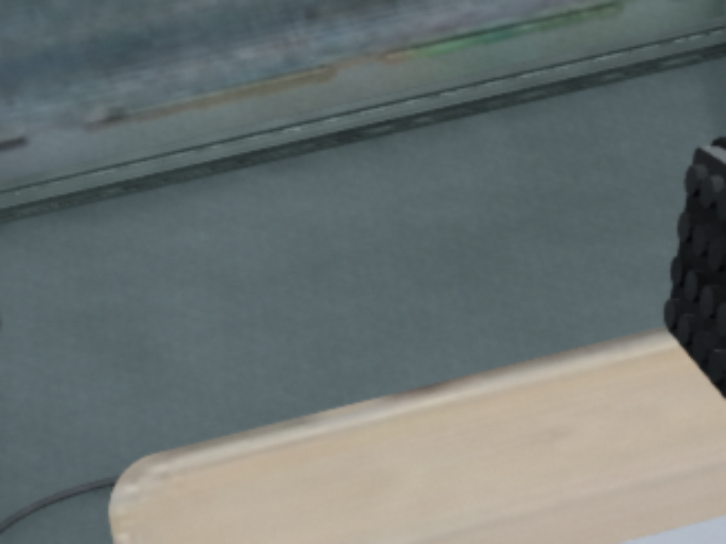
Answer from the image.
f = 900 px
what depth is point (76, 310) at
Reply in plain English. About 3.7 ft from the camera.
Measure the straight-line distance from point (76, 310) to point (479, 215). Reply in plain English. Just about 1.8 ft.
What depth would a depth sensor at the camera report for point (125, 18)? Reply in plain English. Looks like 4.3 ft.
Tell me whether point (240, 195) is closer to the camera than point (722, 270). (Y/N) N
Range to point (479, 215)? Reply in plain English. Approximately 4.0 ft.
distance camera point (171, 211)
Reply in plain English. The depth is 3.9 ft.
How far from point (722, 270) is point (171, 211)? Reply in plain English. Straight line: 3.7 ft.
